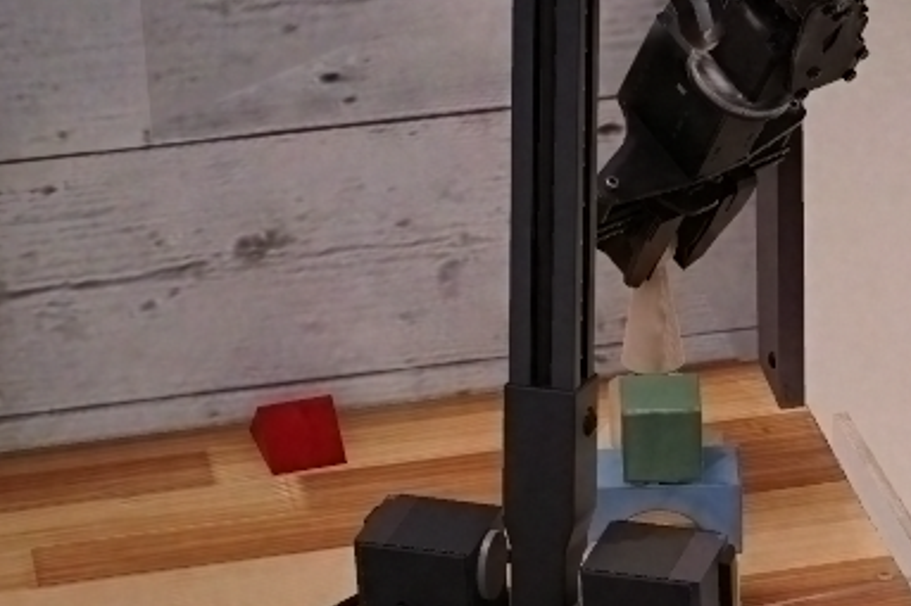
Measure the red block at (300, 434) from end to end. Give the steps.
Actual span: about 3.2 cm
Endpoints: (257, 442), (339, 428)
Apparent span = sqrt((339 - 257)^2 + (442 - 428)^2) = 83 px
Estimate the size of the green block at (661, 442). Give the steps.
Actual span: about 3.8 cm
Endpoints: (659, 375), (663, 482)
Apparent span = sqrt((663 - 659)^2 + (482 - 375)^2) = 107 px
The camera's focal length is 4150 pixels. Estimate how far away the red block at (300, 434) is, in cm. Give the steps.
Distance = focal length * actual span / apparent span = 4150 * 3.2 / 83 = 160.0 cm
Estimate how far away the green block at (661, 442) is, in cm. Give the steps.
Distance = focal length * actual span / apparent span = 4150 * 3.8 / 107 = 147.4 cm
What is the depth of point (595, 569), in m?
1.193
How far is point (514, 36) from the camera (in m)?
1.165
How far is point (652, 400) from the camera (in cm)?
145.0
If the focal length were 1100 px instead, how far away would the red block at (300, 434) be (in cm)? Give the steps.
Distance = focal length * actual span / apparent span = 1100 * 3.2 / 83 = 42.4 cm
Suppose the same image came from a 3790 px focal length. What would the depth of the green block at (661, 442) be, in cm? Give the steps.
Distance = focal length * actual span / apparent span = 3790 * 3.8 / 107 = 134.6 cm
